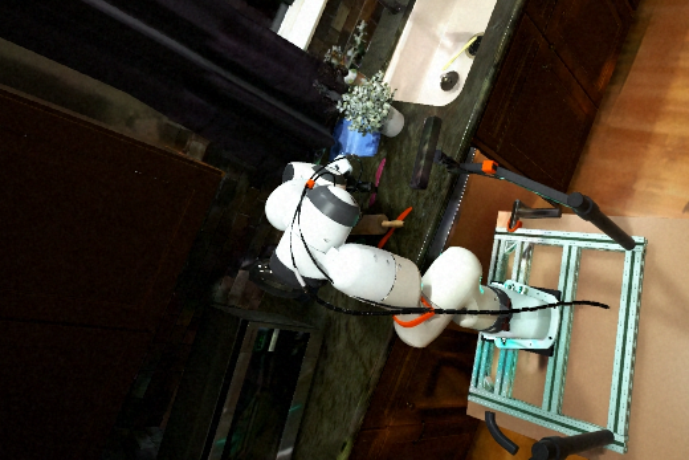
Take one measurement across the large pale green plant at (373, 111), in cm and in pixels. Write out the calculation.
Physical size ~ 19.6 cm
Opposite edges: (360, 86), (387, 136)
Apparent size = sqrt((387 - 360)**2 + (136 - 86)**2) = 57 px
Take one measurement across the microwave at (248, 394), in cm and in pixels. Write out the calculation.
Physical size ~ 38.5 cm
Opposite edges: (181, 377), (303, 409)
Apparent size = sqrt((303 - 181)**2 + (409 - 377)**2) = 126 px
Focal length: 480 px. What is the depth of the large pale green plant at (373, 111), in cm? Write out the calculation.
Depth = focal length * physical size / apparent size = 480 * 19.6 / 57 = 165.1 cm
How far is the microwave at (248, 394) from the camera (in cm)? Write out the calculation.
Depth = focal length * physical size / apparent size = 480 * 38.5 / 126 = 146.7 cm
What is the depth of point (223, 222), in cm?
166.8
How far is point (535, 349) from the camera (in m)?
1.249
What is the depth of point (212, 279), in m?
1.692
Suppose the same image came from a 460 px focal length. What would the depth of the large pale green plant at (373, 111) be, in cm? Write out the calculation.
Depth = focal length * physical size / apparent size = 460 * 19.6 / 57 = 158.2 cm
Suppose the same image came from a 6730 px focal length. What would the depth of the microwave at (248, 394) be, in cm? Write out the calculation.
Depth = focal length * physical size / apparent size = 6730 * 38.5 / 126 = 2056.4 cm
